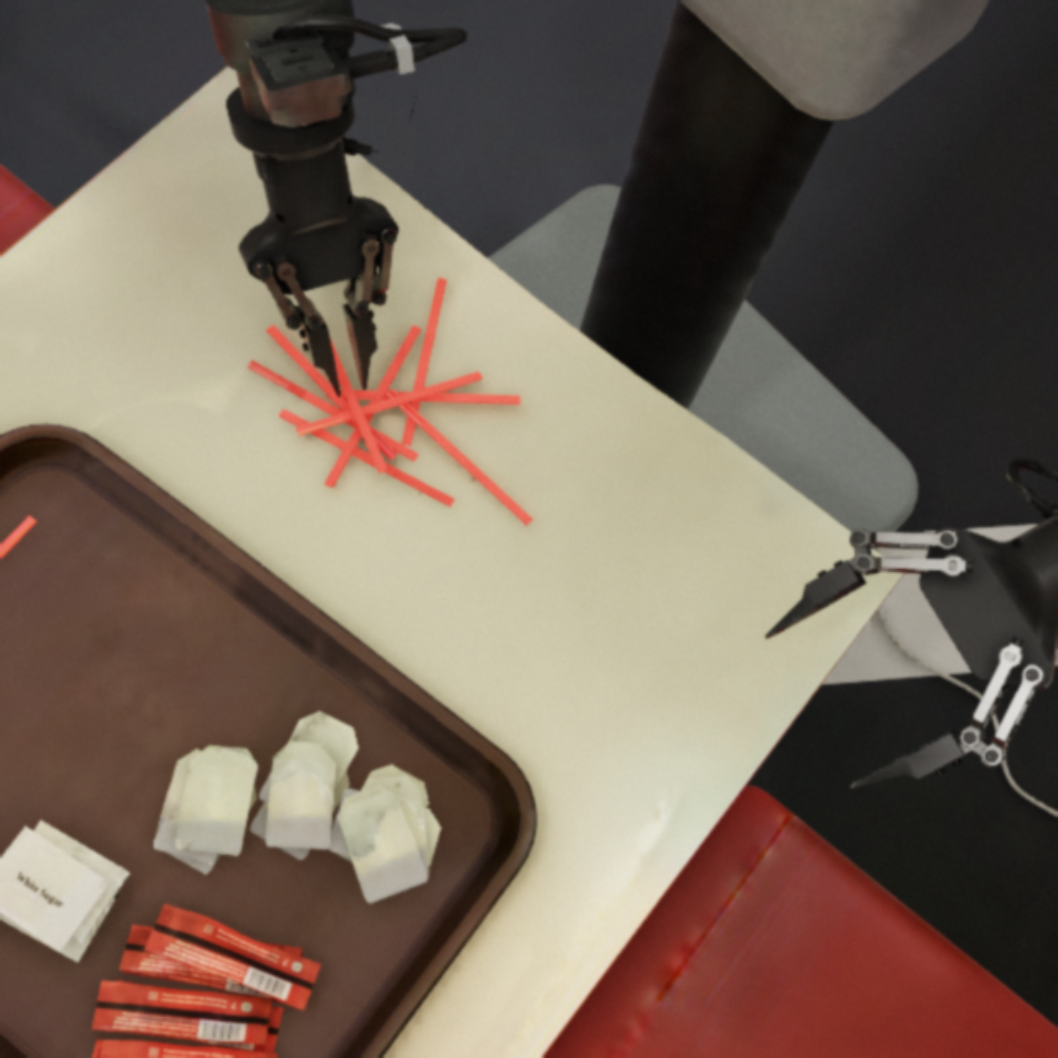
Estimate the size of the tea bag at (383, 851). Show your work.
Real size ≈ 6.1 cm
Endpoints: (362, 791), (398, 892)
Size in pixels = √((398 - 362)² + (892 - 791)²) = 107 px
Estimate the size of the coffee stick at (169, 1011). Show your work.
Real size ≈ 9.4 cm
Endpoints: (97, 1004), (269, 1022)
Size in pixels = √((269 - 97)² + (1022 - 1004)²) = 173 px
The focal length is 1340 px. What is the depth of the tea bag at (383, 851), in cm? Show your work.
Depth = focal length · real size / size in pixels = 1340 · 6.1 / 107 = 76.4 cm
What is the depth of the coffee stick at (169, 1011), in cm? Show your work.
Depth = focal length · real size / size in pixels = 1340 · 9.4 / 173 = 72.8 cm
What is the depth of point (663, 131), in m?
0.936
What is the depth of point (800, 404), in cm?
158.4
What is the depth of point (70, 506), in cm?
84.3
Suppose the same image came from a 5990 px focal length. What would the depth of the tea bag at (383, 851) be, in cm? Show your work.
Depth = focal length · real size / size in pixels = 5990 · 6.1 / 107 = 341.5 cm
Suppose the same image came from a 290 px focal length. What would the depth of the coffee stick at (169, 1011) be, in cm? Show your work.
Depth = focal length · real size / size in pixels = 290 · 9.4 / 173 = 15.8 cm
